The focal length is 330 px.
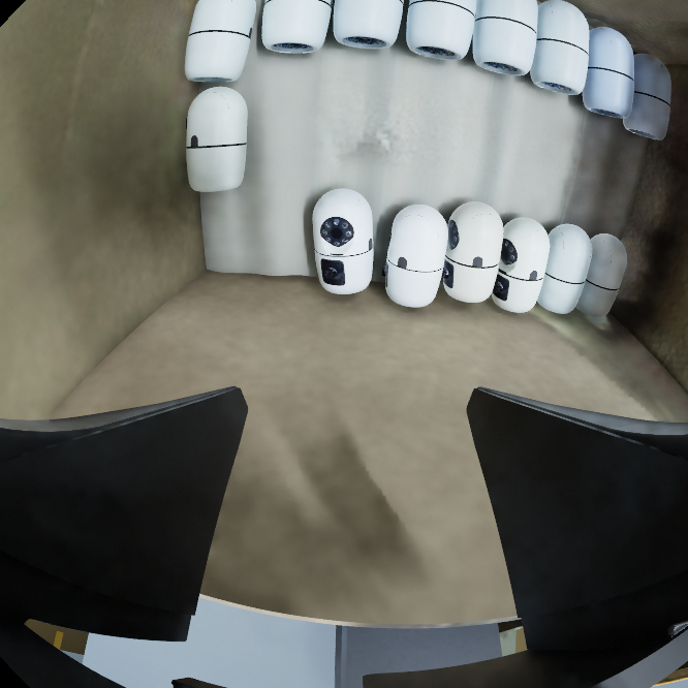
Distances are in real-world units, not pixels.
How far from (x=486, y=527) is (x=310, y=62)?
1.478 ft

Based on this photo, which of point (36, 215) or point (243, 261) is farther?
point (243, 261)

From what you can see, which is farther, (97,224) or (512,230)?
(512,230)

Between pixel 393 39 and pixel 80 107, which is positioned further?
pixel 393 39

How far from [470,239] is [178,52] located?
38.5 centimetres

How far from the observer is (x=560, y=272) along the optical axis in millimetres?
345

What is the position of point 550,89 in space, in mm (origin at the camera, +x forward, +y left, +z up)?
(250, -237, 301)

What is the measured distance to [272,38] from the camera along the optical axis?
0.701 ft

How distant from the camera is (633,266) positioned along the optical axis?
1.132 ft

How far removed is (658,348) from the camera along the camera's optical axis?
293mm

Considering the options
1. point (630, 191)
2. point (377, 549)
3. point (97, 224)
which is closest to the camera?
point (377, 549)

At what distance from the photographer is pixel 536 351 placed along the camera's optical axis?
0.329 metres

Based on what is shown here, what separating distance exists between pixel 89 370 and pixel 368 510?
24.6 centimetres

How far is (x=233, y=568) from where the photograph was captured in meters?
0.123

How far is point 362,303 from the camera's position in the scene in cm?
41.0

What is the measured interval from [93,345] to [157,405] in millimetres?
241

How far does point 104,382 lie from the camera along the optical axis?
219mm

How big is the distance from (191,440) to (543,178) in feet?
1.499

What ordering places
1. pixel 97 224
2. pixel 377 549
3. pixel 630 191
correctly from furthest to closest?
pixel 630 191 → pixel 97 224 → pixel 377 549

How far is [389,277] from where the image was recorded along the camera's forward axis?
378mm

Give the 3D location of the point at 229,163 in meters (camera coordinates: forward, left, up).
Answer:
(0.297, 0.122, 0.188)

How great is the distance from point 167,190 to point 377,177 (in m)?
0.242

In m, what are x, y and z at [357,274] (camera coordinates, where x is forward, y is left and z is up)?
(0.363, -0.015, 0.078)
